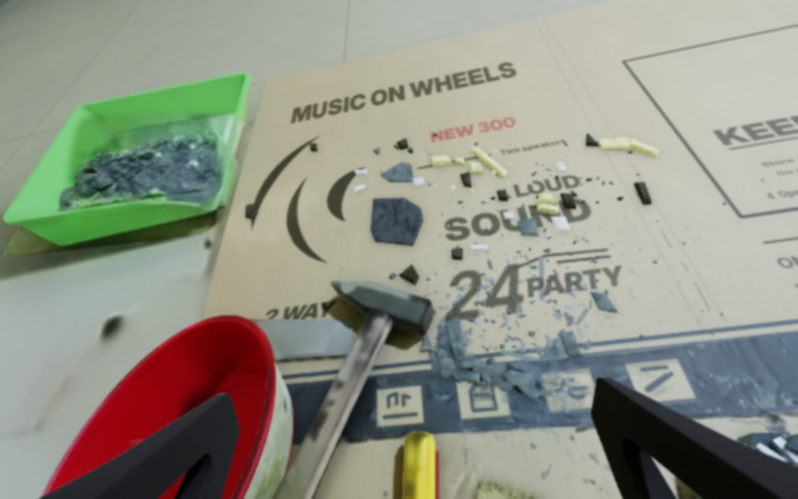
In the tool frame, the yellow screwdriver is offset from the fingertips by 10mm to the right, 213mm down and 135mm forward.
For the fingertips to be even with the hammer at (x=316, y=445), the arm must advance 164mm.
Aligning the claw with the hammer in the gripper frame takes 79mm to the left and 213mm down.
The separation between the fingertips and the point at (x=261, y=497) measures 281mm.
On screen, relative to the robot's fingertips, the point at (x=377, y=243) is higher.
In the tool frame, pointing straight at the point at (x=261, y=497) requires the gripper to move down.
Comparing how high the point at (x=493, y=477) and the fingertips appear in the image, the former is lower.
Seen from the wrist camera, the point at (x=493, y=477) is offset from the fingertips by 76mm to the right.
